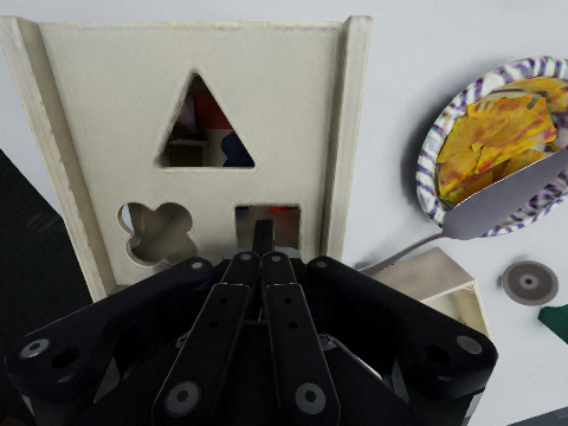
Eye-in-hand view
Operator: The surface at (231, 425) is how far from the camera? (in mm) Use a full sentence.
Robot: The range from the camera to the surface at (231, 425) is 51 mm.
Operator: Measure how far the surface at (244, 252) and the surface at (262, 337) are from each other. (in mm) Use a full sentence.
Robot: A string stretched from the surface at (244, 252) to the surface at (262, 337) would measure 41 mm.
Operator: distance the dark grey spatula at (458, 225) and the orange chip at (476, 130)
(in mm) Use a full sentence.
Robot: The dark grey spatula at (458, 225) and the orange chip at (476, 130) sit about 84 mm from each other.
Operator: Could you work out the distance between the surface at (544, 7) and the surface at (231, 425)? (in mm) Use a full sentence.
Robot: Between the surface at (544, 7) and the surface at (231, 425), the distance is 343 mm.
